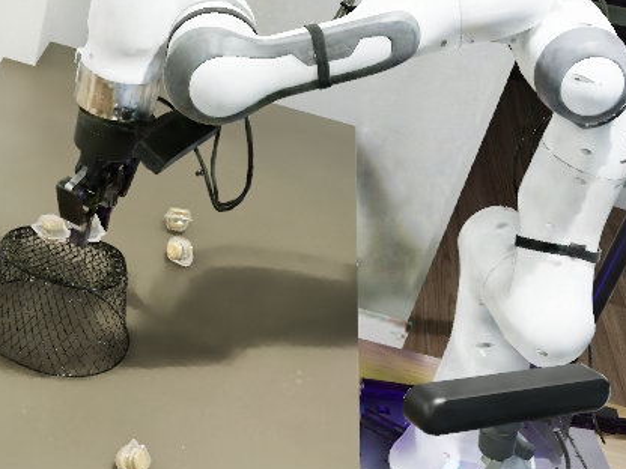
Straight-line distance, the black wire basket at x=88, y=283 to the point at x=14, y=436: 0.20 meters.
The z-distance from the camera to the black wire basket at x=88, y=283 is 1.38 meters.
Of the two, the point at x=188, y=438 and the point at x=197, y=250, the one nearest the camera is the point at x=188, y=438.
